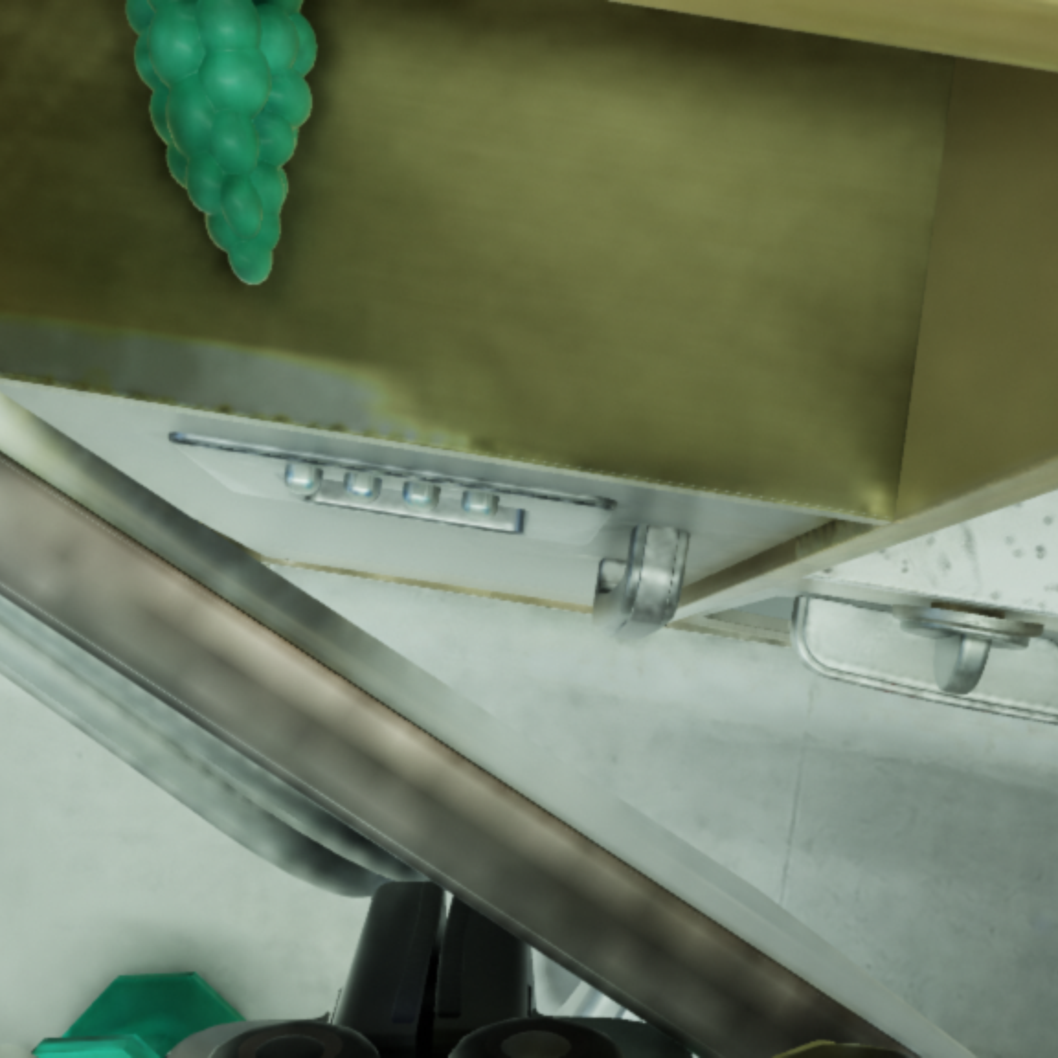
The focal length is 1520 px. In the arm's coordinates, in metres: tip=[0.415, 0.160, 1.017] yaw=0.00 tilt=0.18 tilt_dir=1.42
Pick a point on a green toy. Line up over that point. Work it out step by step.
Green toy: pixel (234, 114)
Where the gripper would land: (483, 716)
Gap right in the picture ~ -0.052 m
Gap up in the picture ~ 0.151 m
Picture right, in the arm's axes = (cos(yaw), sin(yaw)) = (cos(0.00), sin(0.00)) = (1.000, 0.000)
Picture up, in the arm's axes = (-sin(yaw), cos(yaw)) = (0.000, 1.000)
Move = gap right * picture right + gap up * picture up = -0.052 * (1.000, 0.000) + 0.151 * (0.000, 1.000) = (-0.052, 0.151) m
Goal = tip + move = (0.415, 0.160) + (-0.052, 0.151) = (0.363, 0.311) m
Distance to move = sqrt((-0.052)**2 + 0.151**2) = 0.160 m
Already lined up (within 0.02 m)? 0.160 >= 0.02, so no
